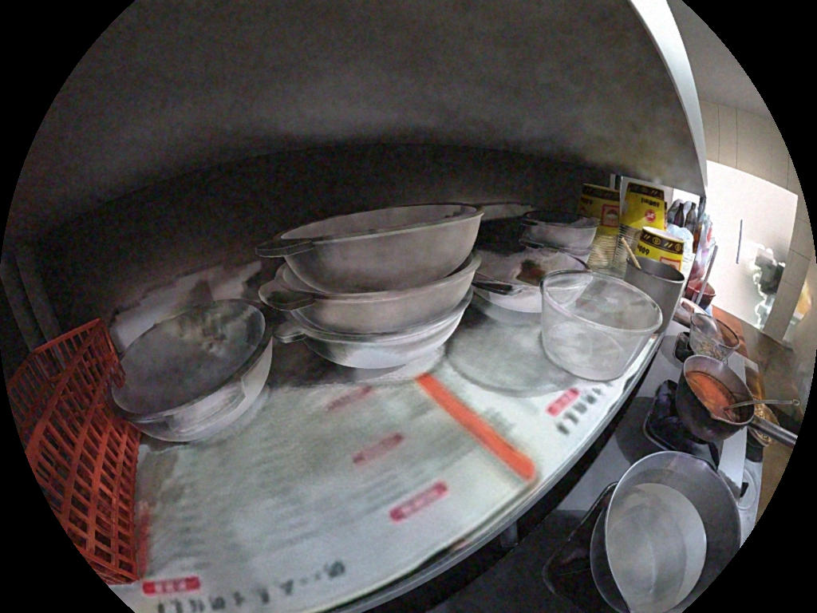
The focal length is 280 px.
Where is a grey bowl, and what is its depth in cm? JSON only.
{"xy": [384, 257], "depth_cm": 19.1}
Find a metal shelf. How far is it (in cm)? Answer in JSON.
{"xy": [392, 590], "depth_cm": 10.0}
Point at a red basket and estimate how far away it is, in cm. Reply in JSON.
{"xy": [123, 437], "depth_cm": 13.6}
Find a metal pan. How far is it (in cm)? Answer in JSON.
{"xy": [649, 507], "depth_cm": 18.5}
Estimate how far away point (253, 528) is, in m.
0.125
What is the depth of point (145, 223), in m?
0.238
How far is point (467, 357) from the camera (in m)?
0.284
